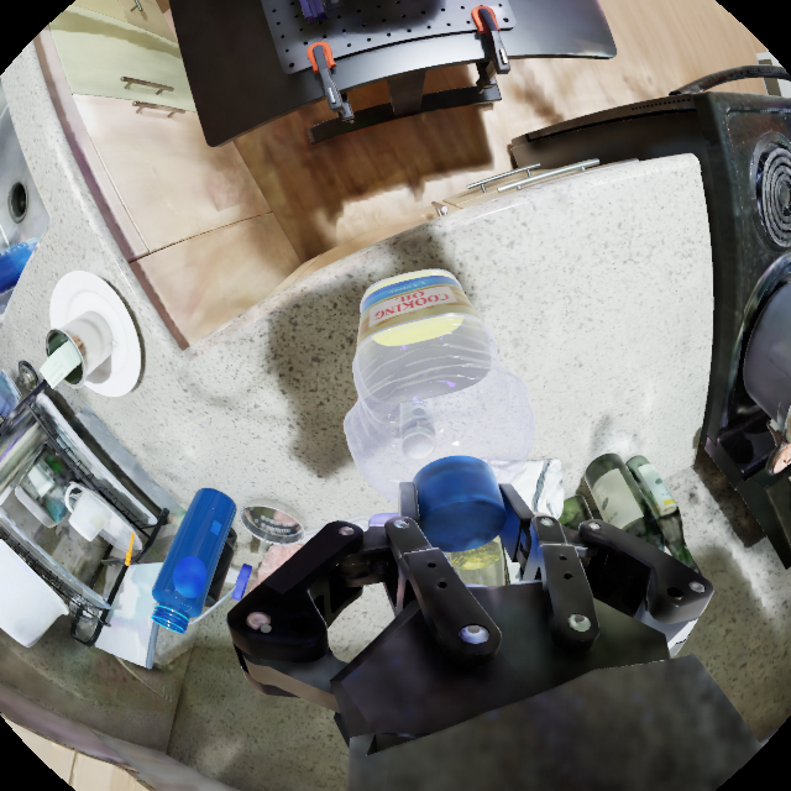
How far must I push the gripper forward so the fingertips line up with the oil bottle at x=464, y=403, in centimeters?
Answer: 0.7 centimeters.
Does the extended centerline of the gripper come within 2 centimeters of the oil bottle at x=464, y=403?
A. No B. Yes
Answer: A
